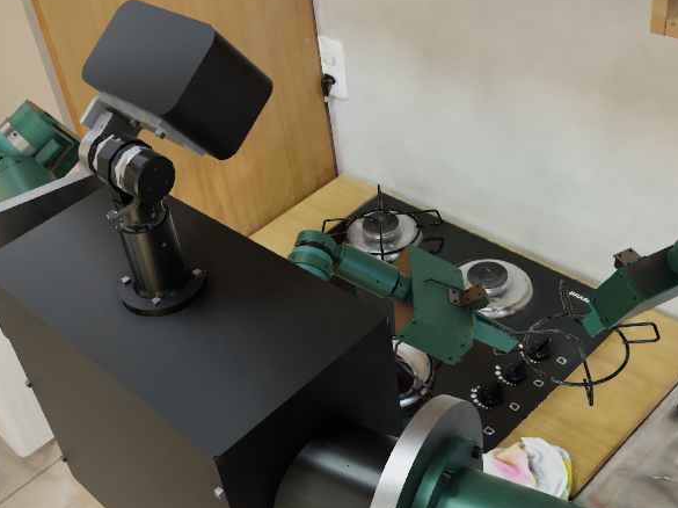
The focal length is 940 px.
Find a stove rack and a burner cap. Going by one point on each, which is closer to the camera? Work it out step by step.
Stove rack: at (580, 346), depth ≈ 121.8 cm
Burner cap: at (493, 278), depth ≈ 151.1 cm
Compare the depths: 121.8 < 151.1
Closer to the camera: stove rack
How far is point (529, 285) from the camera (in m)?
1.522
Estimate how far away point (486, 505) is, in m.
0.582
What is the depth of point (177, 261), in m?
0.695
